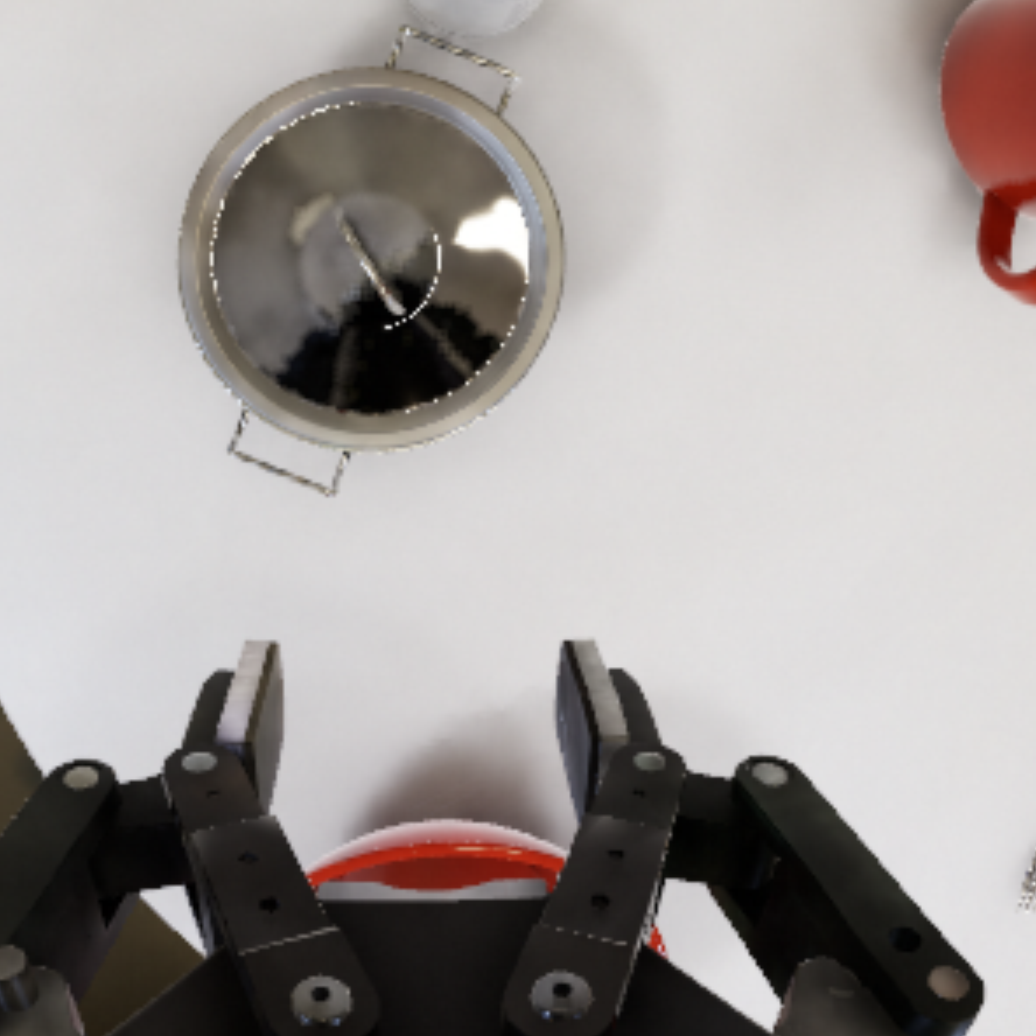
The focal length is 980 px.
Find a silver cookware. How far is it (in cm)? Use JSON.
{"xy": [390, 295], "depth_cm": 23.8}
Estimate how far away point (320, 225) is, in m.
0.244
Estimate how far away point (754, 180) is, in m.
0.277
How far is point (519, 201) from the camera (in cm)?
24.5
